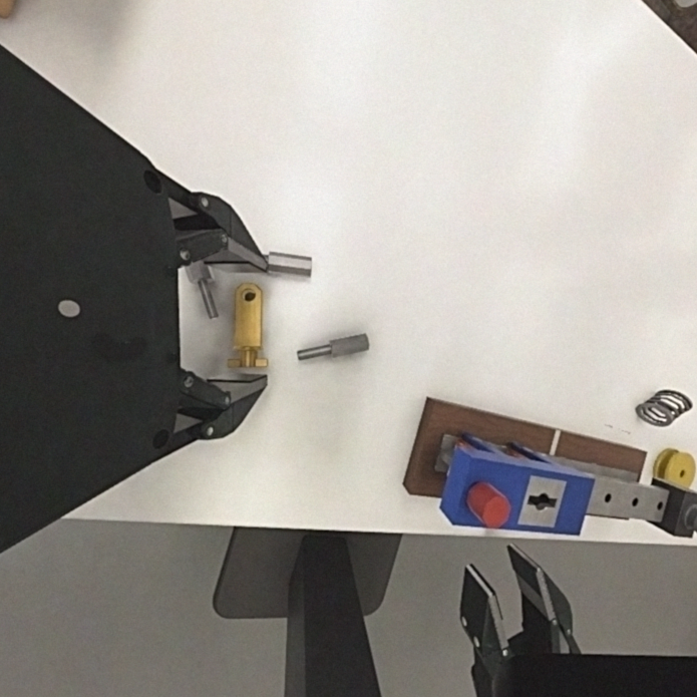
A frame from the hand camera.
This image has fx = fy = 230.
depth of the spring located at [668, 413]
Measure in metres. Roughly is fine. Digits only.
0.24

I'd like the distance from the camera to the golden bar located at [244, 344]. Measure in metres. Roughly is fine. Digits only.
0.17

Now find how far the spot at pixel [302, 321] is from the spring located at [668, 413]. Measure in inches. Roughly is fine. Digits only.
16

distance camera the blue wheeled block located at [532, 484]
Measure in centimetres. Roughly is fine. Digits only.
15

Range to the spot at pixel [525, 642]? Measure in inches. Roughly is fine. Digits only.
8

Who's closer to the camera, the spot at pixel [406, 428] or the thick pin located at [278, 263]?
thick pin located at [278, 263]

